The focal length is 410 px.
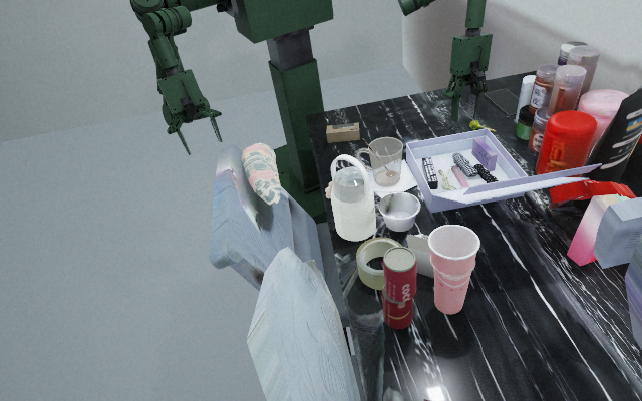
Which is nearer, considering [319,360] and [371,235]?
[319,360]

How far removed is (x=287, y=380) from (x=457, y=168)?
0.748 metres

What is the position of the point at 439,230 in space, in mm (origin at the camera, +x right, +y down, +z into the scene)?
(204, 51, 707)

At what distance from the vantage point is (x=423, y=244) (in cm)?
78.5

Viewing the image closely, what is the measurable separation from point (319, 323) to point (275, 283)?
13.7 cm

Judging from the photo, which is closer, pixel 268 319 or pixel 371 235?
pixel 268 319

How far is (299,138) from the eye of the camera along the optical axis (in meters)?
1.625

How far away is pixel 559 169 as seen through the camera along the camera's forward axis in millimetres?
965

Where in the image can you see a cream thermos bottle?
(346, 220)

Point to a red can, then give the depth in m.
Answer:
(399,271), 0.646 m

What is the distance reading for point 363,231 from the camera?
3.049ft

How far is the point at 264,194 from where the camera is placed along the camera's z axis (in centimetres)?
104.7

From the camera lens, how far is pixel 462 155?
109.2cm

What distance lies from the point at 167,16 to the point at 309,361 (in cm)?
91.3

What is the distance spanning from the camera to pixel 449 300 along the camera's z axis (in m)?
0.738

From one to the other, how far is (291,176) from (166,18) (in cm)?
93.1

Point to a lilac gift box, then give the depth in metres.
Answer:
[510, 176], 1.023 metres

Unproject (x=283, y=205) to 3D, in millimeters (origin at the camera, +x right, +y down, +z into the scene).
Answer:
(-115, 14, 1261)

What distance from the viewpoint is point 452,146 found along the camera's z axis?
113.4 centimetres

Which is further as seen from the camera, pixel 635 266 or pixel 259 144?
pixel 259 144
